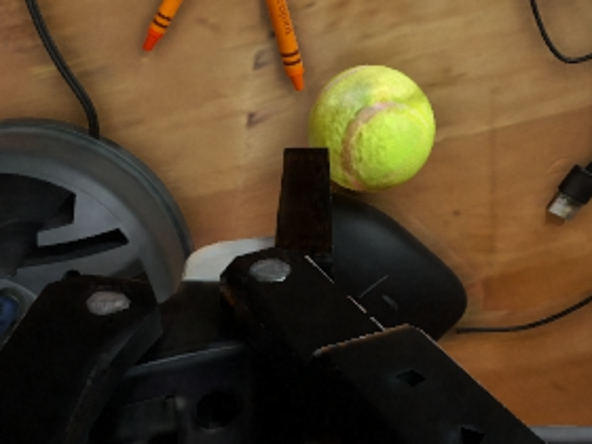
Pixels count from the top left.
1. Estimate how far from the lens the surface at (375,299) is. Round it.
0.55 m.
2. Seen from the camera, which is farther off, the surface at (83,320) or the surface at (34,278)?
The surface at (34,278).
3. How far does the camera sit from the green tennis ball @ (383,117)? Round it.
0.48 m.
